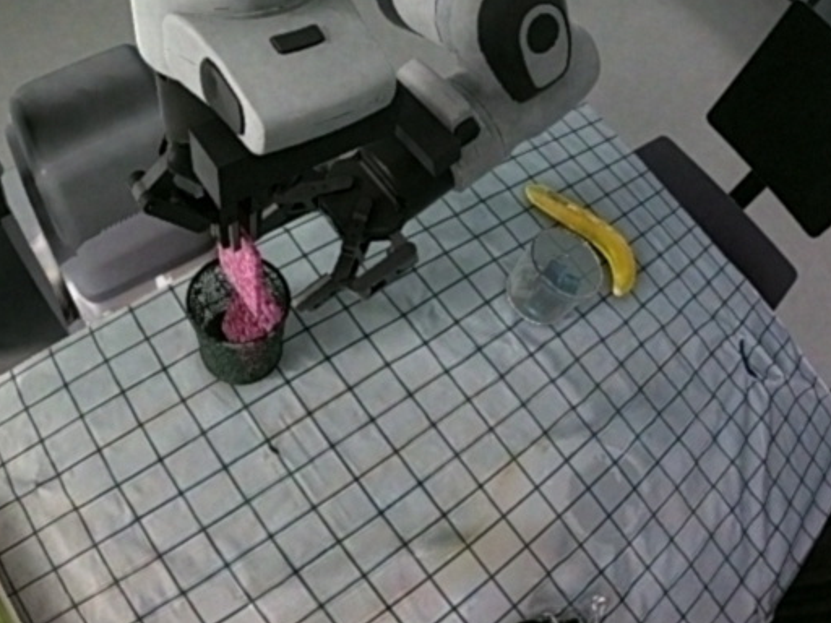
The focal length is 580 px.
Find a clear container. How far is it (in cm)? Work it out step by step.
Pixel: (542, 300)
Endpoints: (512, 268), (559, 319)
Size in the image = sqrt((559 - 512)^2 + (319 - 268)^2) = 69 px
Physical size ≈ 7.7 cm
Depth = focal length * physical size / size in the image = 580 * 7.7 / 69 = 64.7 cm
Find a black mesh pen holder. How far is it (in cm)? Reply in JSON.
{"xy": [211, 357], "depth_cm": 49.5}
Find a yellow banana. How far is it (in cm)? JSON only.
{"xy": [627, 271], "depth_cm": 67.1}
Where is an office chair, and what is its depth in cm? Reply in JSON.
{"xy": [799, 98], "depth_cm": 98.7}
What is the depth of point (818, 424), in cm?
66.8
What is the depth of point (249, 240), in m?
0.37
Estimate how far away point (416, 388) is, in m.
0.58
